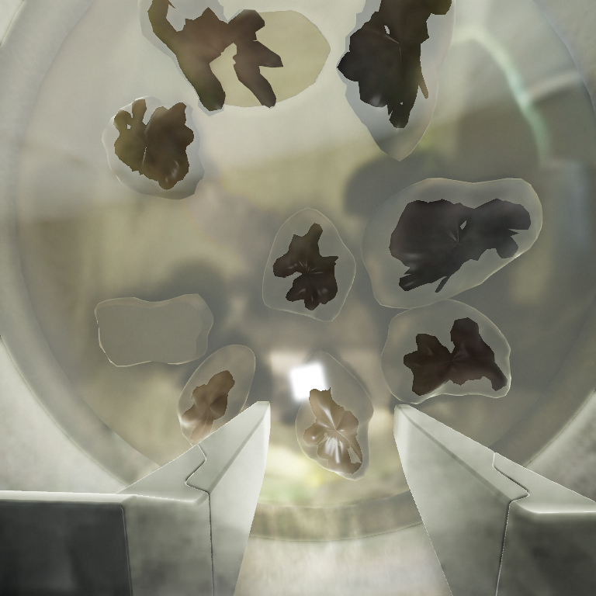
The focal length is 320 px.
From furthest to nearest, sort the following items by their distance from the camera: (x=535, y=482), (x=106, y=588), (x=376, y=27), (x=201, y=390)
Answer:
(x=201, y=390)
(x=376, y=27)
(x=535, y=482)
(x=106, y=588)

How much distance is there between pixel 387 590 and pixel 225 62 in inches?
6.23

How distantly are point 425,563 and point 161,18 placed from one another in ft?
0.567

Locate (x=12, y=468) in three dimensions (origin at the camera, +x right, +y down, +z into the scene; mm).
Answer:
(-83, 50, 92)

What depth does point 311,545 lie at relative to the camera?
0.110 m

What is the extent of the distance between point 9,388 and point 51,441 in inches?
0.84

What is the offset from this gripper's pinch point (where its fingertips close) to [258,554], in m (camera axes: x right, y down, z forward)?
(-0.025, 0.046, 0.001)

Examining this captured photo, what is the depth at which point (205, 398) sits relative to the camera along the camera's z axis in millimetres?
99

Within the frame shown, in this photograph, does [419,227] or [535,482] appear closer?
[535,482]

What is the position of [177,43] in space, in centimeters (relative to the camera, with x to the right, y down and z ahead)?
(-3.1, -6.5, 8.1)

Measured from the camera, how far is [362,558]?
0.105 meters

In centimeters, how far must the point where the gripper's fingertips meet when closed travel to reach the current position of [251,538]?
5.2

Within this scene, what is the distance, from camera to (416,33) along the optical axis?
0.258 ft

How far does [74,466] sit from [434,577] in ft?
0.388

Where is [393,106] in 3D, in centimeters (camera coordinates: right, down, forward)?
(2.5, -5.0, 8.3)

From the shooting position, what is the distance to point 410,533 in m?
0.107

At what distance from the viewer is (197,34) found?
0.263 feet

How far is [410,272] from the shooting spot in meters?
0.092

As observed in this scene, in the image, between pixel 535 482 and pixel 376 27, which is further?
pixel 376 27

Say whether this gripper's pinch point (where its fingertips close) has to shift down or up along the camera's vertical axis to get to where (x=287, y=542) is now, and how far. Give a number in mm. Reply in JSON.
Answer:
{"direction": "down", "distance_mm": 45}

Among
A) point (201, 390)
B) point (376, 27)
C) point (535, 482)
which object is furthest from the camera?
point (201, 390)

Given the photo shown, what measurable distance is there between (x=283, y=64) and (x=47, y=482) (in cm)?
13.8

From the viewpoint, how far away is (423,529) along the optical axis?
10.6 cm

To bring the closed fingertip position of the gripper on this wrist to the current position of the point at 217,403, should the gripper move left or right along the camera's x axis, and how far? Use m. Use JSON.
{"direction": "left", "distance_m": 0.037}

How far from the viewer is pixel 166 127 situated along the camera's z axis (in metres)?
0.084
